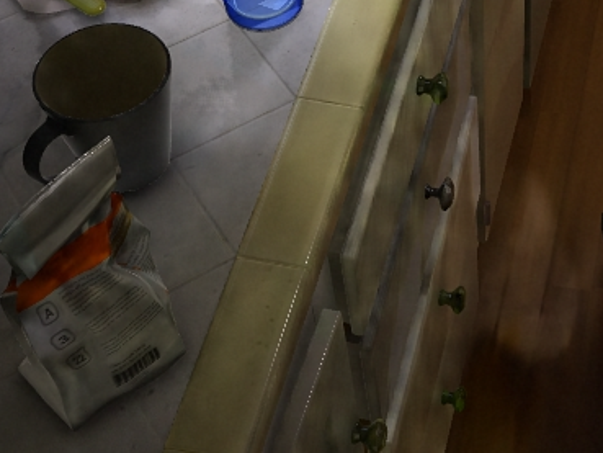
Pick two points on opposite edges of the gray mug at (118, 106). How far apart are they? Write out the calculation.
Actual size ≈ 9.3 cm
Endpoints: (36, 101), (171, 110)
Size in the image = √((171 − 36)² + (110 − 101)²) = 135 px
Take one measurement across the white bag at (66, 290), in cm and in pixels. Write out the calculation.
Actual size ≈ 10.0 cm
Endpoints: (3, 310), (155, 264)
Size in the image = √((155 − 3)² + (310 − 264)²) = 159 px
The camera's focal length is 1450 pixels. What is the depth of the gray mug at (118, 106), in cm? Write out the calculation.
Distance = focal length × actual size ÷ size in the image = 1450 × 9.3 ÷ 135 = 99.9 cm
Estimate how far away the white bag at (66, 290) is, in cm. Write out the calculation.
Distance = focal length × actual size ÷ size in the image = 1450 × 10.0 ÷ 159 = 91.2 cm
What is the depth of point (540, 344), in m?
2.046
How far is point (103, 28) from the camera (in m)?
1.055
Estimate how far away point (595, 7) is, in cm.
249.9
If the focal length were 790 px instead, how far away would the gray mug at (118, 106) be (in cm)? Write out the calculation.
Distance = focal length × actual size ÷ size in the image = 790 × 9.3 ÷ 135 = 54.4 cm
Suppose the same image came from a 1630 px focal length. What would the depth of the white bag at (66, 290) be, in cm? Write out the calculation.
Distance = focal length × actual size ÷ size in the image = 1630 × 10.0 ÷ 159 = 102.5 cm
